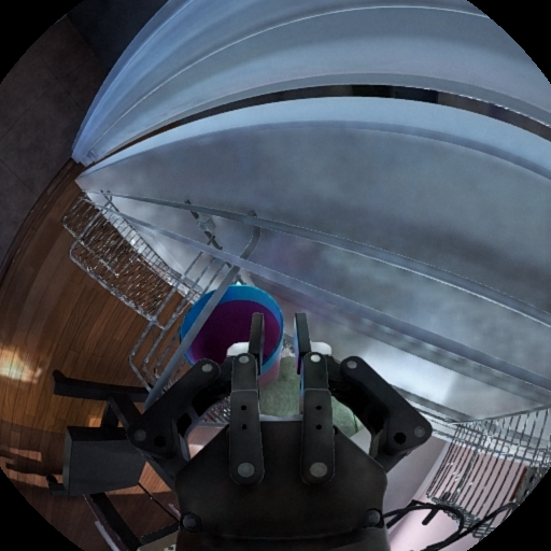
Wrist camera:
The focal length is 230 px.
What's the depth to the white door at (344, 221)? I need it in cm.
About 8.6 centimetres.

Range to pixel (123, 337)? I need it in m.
About 0.864 metres.

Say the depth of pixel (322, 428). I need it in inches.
The depth is 2.9 inches.

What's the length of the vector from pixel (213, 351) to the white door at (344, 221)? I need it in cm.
Straight line: 17.9 centimetres.

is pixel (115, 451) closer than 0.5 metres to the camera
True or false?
false

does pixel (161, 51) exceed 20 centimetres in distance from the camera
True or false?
false

